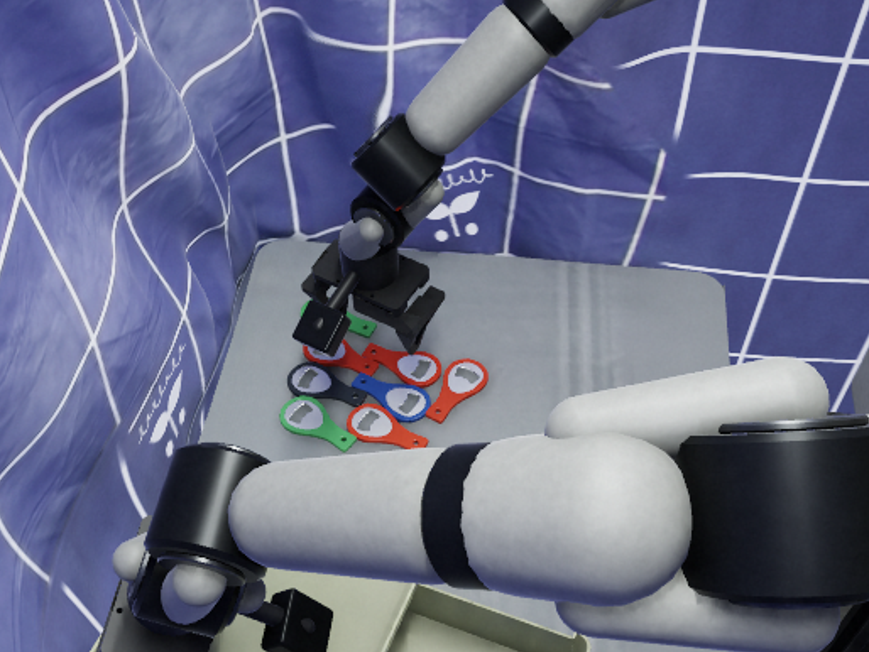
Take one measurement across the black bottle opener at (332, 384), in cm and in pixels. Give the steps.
Actual size ≈ 8.5 cm
Edges: (287, 376), (359, 389)
Apparent size = √((359 − 287)² + (389 − 376)²) = 73 px
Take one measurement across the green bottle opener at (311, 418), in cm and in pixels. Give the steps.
Actual size ≈ 8.7 cm
Edges: (282, 408), (353, 434)
Apparent size = √((353 − 282)² + (434 − 408)²) = 76 px
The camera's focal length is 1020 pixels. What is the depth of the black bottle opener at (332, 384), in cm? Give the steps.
Depth = focal length × actual size ÷ apparent size = 1020 × 8.5 ÷ 73 = 118.8 cm
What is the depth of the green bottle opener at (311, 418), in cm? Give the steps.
Depth = focal length × actual size ÷ apparent size = 1020 × 8.7 ÷ 76 = 116.8 cm
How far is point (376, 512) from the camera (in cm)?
44.0
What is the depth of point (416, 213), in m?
0.89
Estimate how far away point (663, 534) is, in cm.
38.0
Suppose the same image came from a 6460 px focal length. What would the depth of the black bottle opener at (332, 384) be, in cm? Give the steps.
Depth = focal length × actual size ÷ apparent size = 6460 × 8.5 ÷ 73 = 752.2 cm
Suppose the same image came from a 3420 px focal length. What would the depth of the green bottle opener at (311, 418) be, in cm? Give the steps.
Depth = focal length × actual size ÷ apparent size = 3420 × 8.7 ÷ 76 = 391.5 cm
